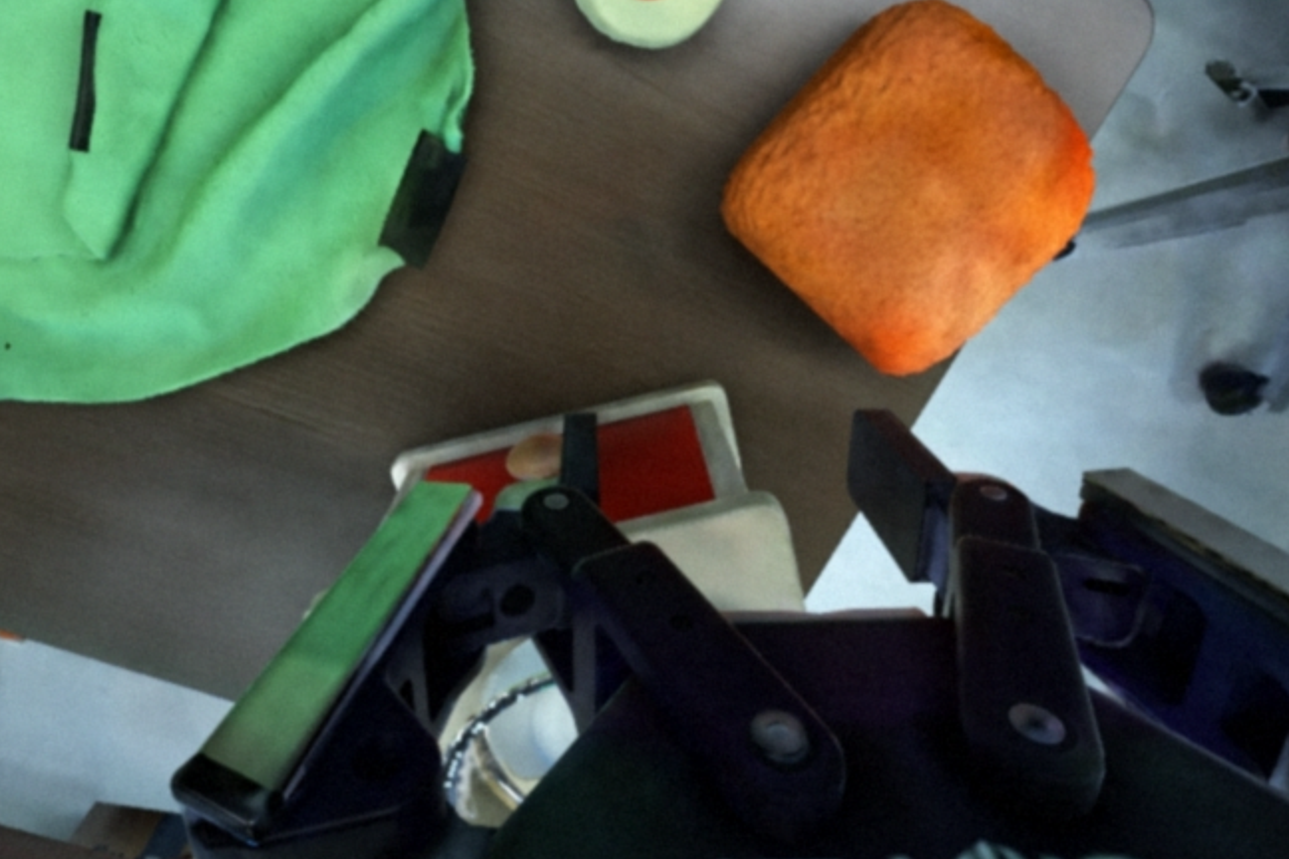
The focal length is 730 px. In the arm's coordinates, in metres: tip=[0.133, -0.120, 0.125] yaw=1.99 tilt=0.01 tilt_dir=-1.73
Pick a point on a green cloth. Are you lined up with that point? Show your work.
Green cloth: at (100, 168)
Spot straight below the gripper: (667, 297)
Error right in the picture ≈ -0.210 m
Error up in the picture ≈ 0.055 m
Picture right, in the arm's axes = (cos(yaw), sin(yaw)) = (cos(1.99), sin(1.99)) = (-0.407, 0.913)
Picture up, in the arm's axes = (-sin(yaw), cos(yaw)) = (-0.913, -0.407)
Move = error right · picture right + error up · picture up = -0.210 · (-0.407, 0.913) + 0.055 · (-0.913, -0.407) = (0.035, -0.214) m
Goal = tip + move = (0.133, -0.120) + (0.035, -0.214) = (0.168, -0.334) m
Distance to move = √(0.035² + (-0.214)²) = 0.217 m
Lined up (within 0.02 m)? 0.217 ≥ 0.02, so no
